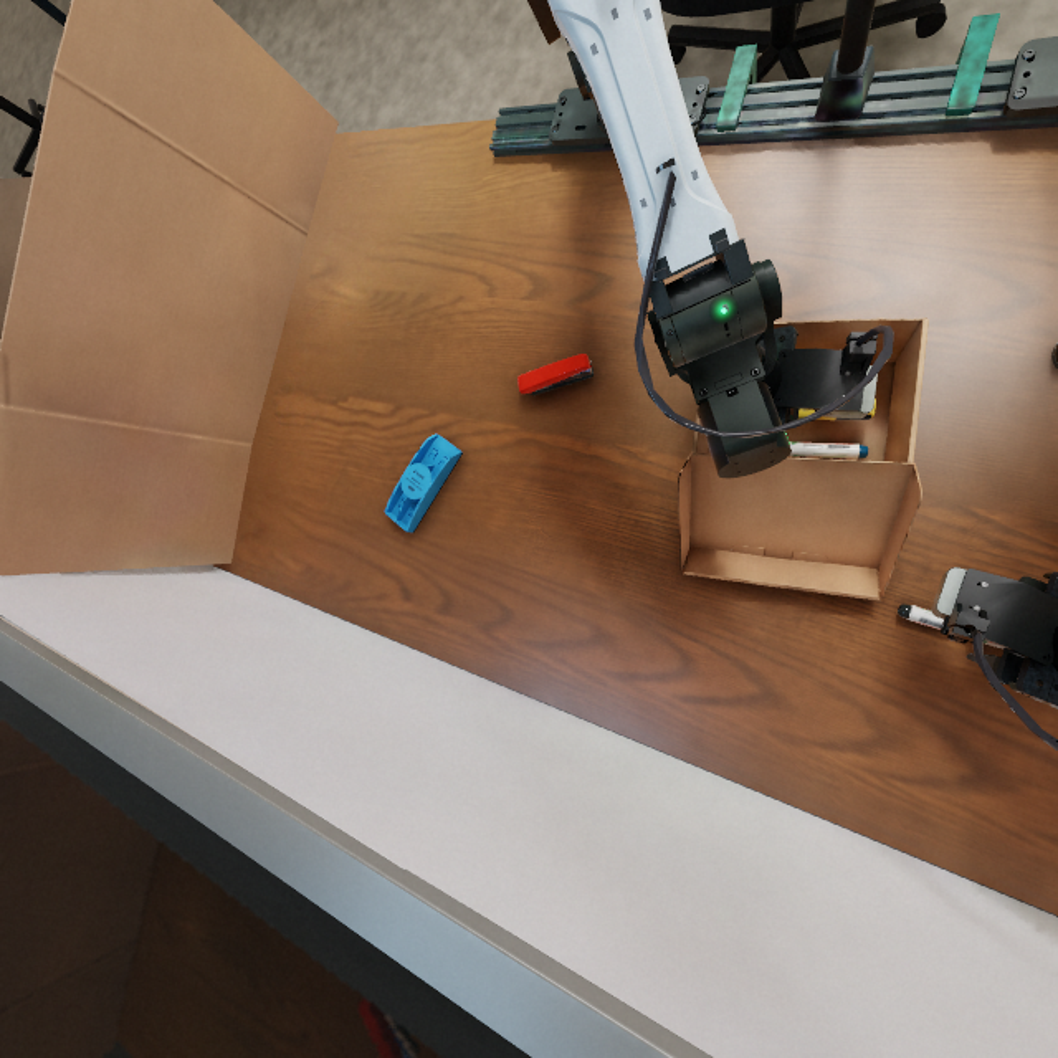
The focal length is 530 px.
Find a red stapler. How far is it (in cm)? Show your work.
Pixel: (571, 372)
Edge pixels: (519, 386), (591, 364)
Apparent size = sqrt((591 - 519)**2 + (386 - 364)**2) = 75 px
True size ~ 10.2 cm
Depth = focal length * true size / apparent size = 530 * 10.2 / 75 = 72.1 cm
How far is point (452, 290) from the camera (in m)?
0.803
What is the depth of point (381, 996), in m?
0.284
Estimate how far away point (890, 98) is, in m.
0.576
